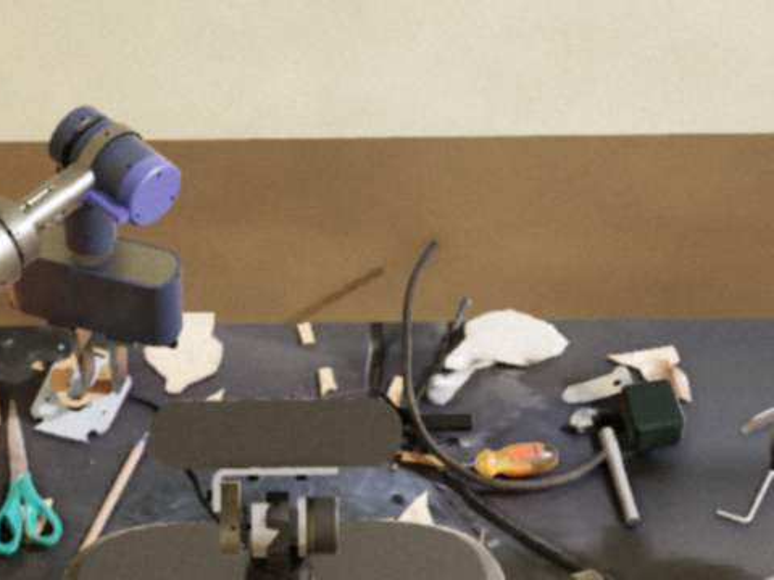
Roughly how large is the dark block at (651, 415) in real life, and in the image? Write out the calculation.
Actual size ≈ 6.1 cm
Edge pixels: (646, 381), (657, 447)
Size in the image = sqrt((657 - 646)^2 + (447 - 381)^2) = 67 px
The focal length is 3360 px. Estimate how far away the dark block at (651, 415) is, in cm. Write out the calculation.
Depth = focal length * actual size / size in the image = 3360 * 6.1 / 67 = 305.9 cm
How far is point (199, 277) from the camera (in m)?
3.23
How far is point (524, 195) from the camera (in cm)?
314.3
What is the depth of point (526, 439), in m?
3.05
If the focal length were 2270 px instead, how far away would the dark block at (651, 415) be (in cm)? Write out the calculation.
Depth = focal length * actual size / size in the image = 2270 * 6.1 / 67 = 206.7 cm
